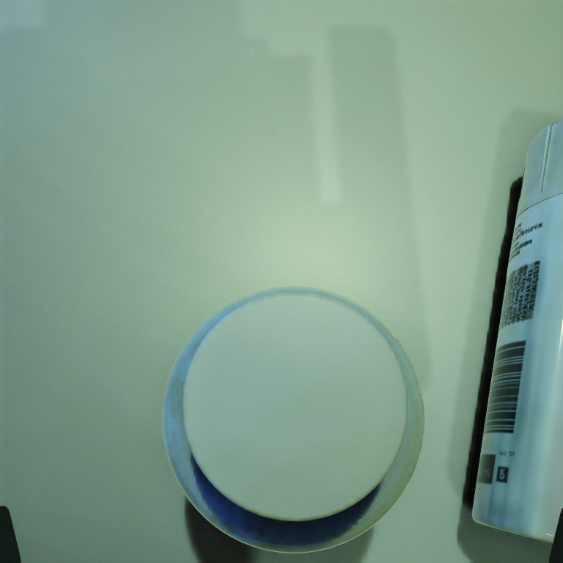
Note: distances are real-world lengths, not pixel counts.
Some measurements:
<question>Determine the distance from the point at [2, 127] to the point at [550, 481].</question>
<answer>210 millimetres</answer>
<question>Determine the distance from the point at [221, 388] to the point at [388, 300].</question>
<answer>114 millimetres</answer>
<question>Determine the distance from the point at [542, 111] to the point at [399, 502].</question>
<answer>146 millimetres</answer>
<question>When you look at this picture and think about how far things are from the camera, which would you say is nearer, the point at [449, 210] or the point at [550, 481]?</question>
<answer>the point at [550, 481]</answer>
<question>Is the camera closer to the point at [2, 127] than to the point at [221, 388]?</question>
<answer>no</answer>
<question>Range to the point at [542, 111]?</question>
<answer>236 millimetres</answer>
